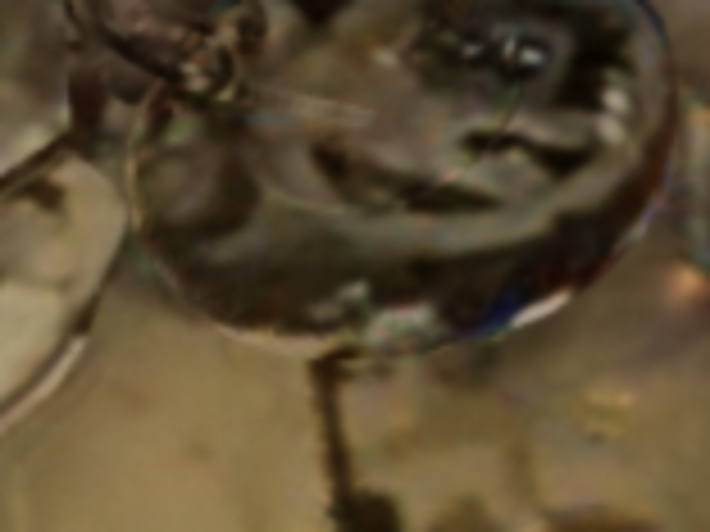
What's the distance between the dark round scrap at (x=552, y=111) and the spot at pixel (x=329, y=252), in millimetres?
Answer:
47 millimeters
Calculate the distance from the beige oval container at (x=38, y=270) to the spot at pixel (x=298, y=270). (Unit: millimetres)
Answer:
50 millimeters
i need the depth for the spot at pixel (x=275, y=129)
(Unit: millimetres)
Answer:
258 millimeters
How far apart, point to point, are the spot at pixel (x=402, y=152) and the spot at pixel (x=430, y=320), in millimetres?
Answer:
35 millimeters
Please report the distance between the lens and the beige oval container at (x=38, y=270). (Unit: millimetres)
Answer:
231 millimeters
